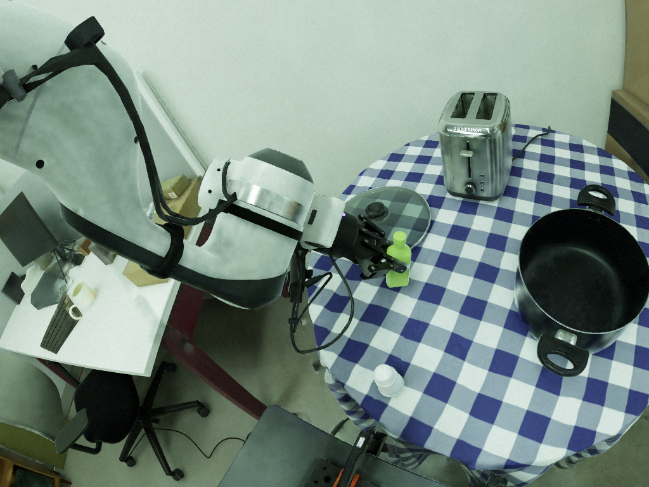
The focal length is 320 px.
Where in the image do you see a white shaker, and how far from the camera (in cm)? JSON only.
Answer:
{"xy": [388, 380], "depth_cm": 44.3}

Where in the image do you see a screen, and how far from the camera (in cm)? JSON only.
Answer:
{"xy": [27, 244], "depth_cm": 124.1}

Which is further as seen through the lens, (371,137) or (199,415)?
(199,415)

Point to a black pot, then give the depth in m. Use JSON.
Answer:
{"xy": [578, 307], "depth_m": 0.434}

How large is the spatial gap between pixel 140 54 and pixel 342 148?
79.8 cm

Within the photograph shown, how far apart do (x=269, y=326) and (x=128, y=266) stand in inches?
33.67

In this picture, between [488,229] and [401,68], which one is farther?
[401,68]

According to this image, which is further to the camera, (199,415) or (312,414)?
(199,415)

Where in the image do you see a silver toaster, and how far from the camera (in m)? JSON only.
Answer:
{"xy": [475, 151], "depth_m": 0.595}

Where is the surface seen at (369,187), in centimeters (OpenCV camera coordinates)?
(12.2, -15.3, 86.0)

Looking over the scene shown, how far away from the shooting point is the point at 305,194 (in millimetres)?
335

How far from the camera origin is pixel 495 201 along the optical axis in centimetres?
66.4

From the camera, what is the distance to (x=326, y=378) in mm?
678

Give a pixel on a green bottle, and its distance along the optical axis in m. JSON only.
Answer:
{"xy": [399, 249], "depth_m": 0.515}

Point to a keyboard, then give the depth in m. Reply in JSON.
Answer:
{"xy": [59, 328], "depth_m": 1.015}

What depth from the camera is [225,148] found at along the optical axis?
3.683 ft

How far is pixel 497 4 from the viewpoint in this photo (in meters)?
0.65

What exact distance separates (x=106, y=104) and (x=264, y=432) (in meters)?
0.51

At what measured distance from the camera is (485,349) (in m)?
0.47

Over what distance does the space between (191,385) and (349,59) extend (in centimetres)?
169.5

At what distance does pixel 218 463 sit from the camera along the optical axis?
46.35 inches

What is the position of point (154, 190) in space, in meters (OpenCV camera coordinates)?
(-0.114, -0.035, 0.192)

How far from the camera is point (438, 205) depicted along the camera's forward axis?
2.375 feet
